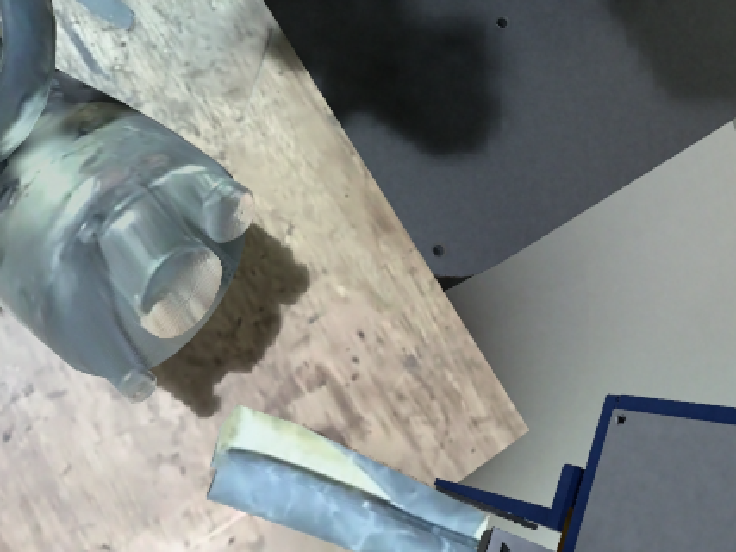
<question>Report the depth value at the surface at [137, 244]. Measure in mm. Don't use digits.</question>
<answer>Two hundred thirty-five millimetres</answer>
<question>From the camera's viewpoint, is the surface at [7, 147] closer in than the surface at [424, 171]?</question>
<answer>Yes</answer>
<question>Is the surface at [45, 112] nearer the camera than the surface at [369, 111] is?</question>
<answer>Yes</answer>
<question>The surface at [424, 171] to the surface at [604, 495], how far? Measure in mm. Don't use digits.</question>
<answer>Three hundred twenty-six millimetres</answer>
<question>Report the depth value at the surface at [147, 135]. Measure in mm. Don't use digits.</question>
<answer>Two hundred fifty-two millimetres</answer>
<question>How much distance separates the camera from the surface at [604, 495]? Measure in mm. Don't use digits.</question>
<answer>Two hundred fifty-two millimetres</answer>
